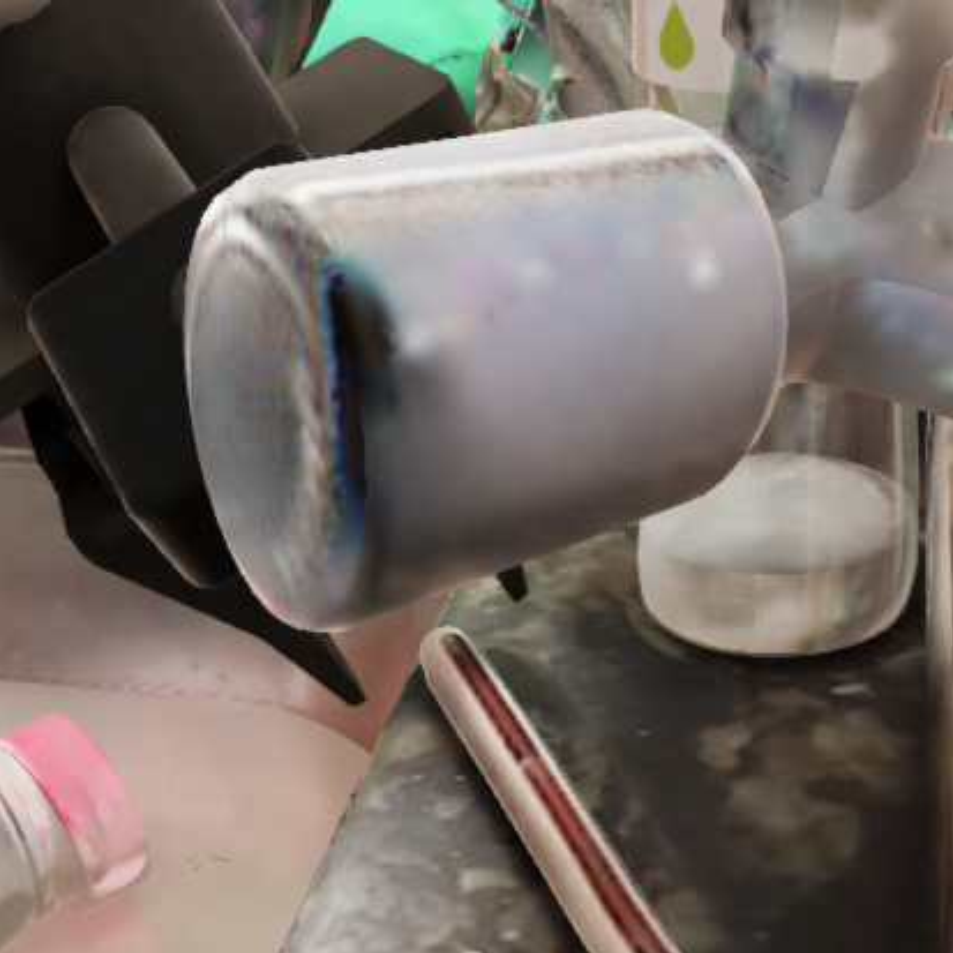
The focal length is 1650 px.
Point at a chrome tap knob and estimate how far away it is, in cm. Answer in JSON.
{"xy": [624, 305], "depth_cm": 13.2}
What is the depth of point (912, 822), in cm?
30.8
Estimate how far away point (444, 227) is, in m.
0.128
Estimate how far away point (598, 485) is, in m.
0.137
